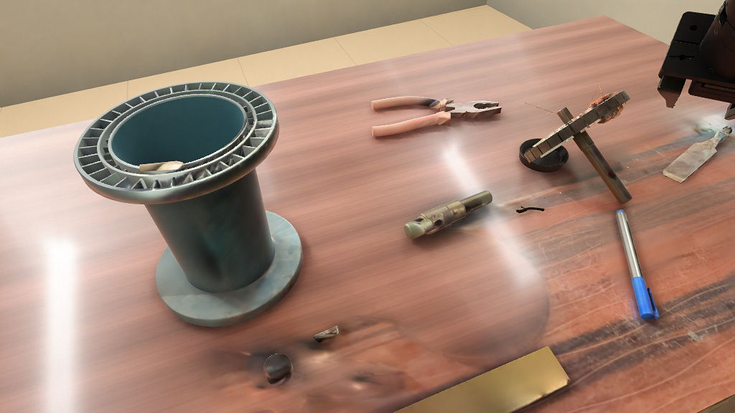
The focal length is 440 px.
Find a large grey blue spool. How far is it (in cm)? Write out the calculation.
Position in the image: (217, 277)
Edges: (145, 92), (281, 299)
Size in pixels = √((281 − 145)² + (299 − 92)²) = 248 px
Physical size ≈ 22.9 cm
Depth = focal length × physical size / size in pixels = 440 × 22.9 / 248 = 40.6 cm
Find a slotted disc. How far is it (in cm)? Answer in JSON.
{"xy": [596, 110], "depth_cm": 46.1}
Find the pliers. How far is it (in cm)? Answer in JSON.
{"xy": [442, 118], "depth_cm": 64.0}
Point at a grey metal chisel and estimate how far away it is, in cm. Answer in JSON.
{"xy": [675, 169], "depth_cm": 55.6}
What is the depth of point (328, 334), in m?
0.40
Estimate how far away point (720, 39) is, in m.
0.35
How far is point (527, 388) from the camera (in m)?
0.36
